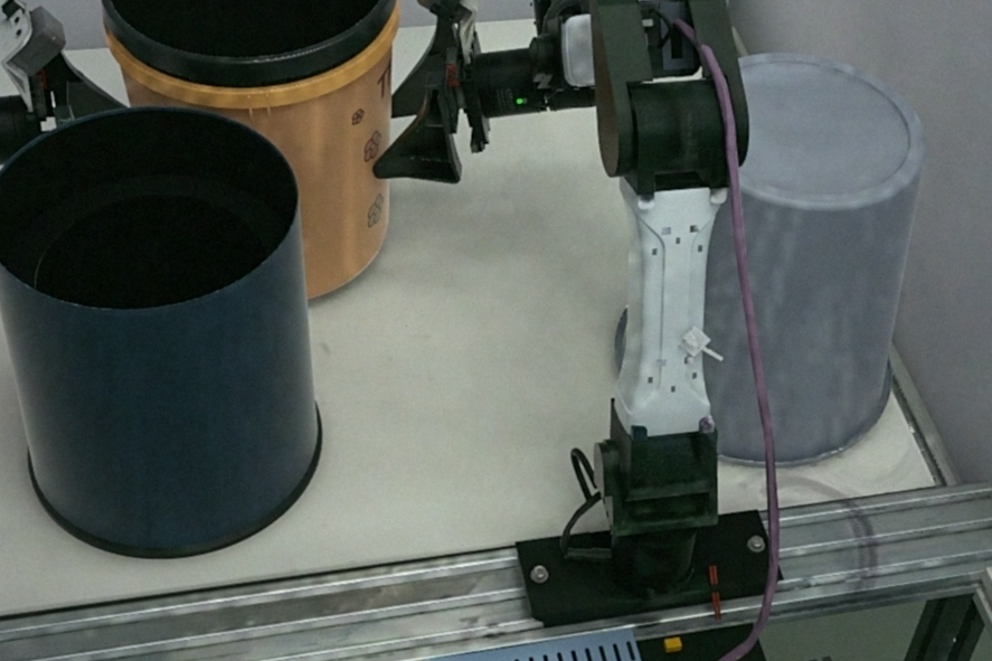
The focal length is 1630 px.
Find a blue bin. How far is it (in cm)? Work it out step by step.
Pixel: (170, 409)
Edge pixels: (121, 108), (205, 554)
Apparent span = √((205 - 121)² + (554 - 108)²) = 454 px
Real span ≈ 35.2 cm
Depth = focal length × real span / apparent span = 1630 × 35.2 / 454 = 126.4 cm
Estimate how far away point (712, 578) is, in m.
1.275
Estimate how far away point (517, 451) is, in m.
1.381
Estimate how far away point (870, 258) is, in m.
1.268
